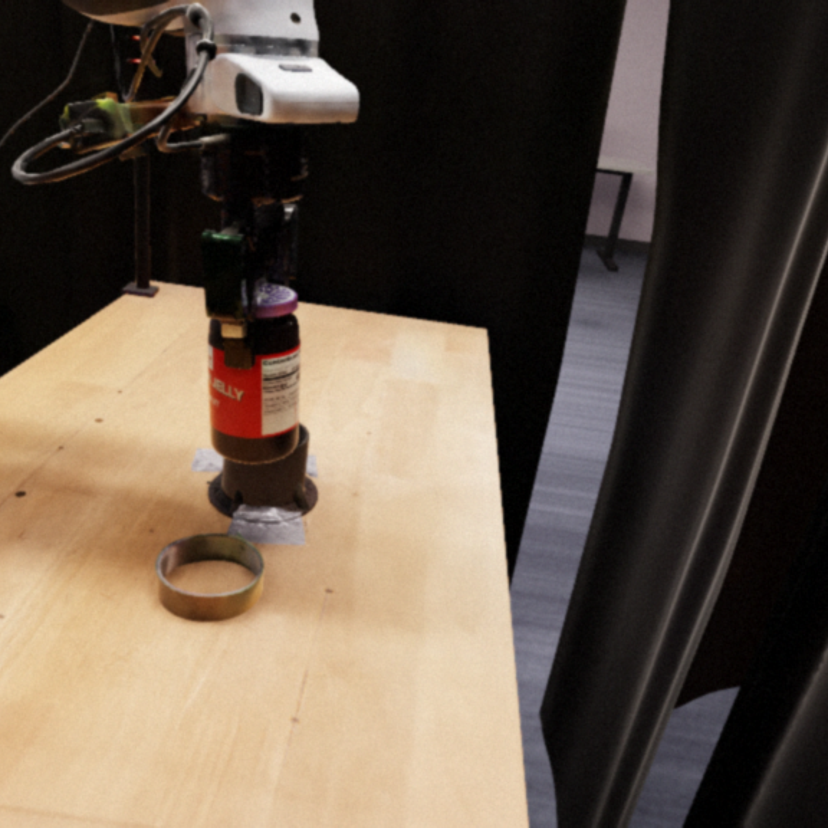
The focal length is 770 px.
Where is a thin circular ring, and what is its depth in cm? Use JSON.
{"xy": [168, 561], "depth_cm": 61.5}
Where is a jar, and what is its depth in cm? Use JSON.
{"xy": [263, 404], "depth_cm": 58.8}
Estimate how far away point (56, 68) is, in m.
1.21
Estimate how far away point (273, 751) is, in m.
0.48
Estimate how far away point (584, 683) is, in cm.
140.1
